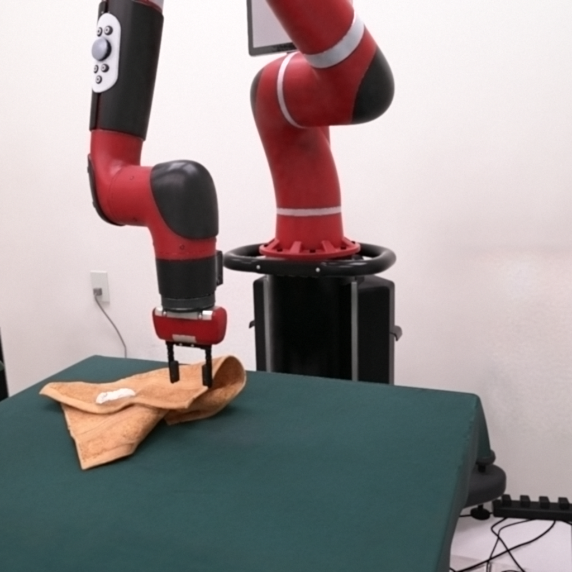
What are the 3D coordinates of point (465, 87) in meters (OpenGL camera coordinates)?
(0.506, 0.558, -1.872)

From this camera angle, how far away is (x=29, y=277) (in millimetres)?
2591

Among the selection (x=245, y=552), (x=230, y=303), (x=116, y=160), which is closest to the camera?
(x=245, y=552)

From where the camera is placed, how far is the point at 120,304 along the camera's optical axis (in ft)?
8.08

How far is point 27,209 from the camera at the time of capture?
2522 millimetres

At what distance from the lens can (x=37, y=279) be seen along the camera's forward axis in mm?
2580

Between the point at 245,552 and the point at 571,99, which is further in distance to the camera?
the point at 571,99

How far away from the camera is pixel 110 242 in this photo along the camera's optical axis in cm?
241.9

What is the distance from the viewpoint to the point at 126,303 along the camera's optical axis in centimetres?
245.3

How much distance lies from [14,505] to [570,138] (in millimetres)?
1633

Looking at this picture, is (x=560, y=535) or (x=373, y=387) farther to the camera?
(x=560, y=535)

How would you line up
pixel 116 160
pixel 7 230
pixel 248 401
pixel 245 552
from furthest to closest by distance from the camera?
1. pixel 7 230
2. pixel 248 401
3. pixel 116 160
4. pixel 245 552

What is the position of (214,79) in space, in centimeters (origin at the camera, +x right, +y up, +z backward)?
(-23.1, 66.4, -213.6)

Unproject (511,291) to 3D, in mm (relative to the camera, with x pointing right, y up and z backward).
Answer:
(662, -17, -1951)

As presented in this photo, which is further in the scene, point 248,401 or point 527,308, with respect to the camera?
point 527,308

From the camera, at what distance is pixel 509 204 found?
189.9 centimetres

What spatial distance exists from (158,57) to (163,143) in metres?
1.32

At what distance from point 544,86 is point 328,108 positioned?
3.085ft

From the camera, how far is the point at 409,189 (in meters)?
1.99

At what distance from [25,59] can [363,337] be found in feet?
5.65

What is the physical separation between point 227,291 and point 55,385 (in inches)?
47.79

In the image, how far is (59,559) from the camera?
0.69 meters

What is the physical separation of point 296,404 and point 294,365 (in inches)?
11.71
